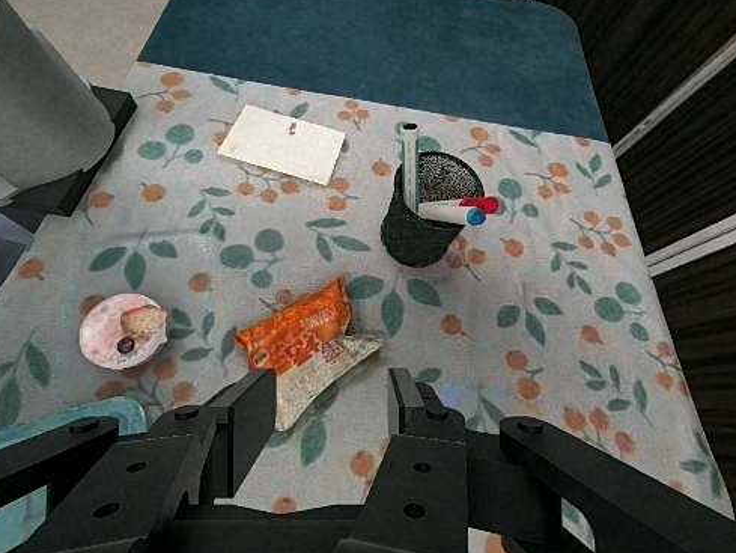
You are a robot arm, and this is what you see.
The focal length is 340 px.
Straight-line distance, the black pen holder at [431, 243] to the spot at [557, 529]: 287 mm.
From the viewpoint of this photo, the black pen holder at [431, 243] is 343 mm away.
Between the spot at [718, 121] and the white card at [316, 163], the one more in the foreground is the white card at [316, 163].
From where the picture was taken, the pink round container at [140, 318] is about 302 mm away.
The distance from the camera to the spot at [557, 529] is 70 mm.
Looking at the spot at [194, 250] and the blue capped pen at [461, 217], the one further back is the spot at [194, 250].
